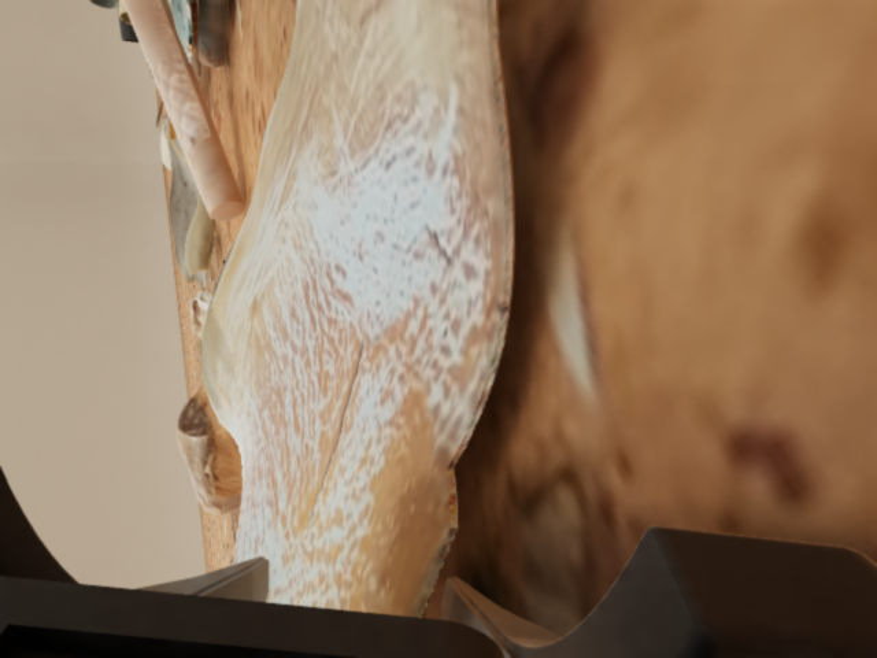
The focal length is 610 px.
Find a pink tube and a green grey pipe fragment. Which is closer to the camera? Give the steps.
Pink tube: at (225, 191), depth: about 45.5 cm
Green grey pipe fragment: at (204, 226), depth: about 71.7 cm
Comparison: 45.5 < 71.7
Answer: pink tube
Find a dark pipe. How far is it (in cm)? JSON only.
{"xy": [210, 14], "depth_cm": 44.4}
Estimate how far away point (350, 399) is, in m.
0.204
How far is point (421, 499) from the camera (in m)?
0.133
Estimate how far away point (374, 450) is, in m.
0.172
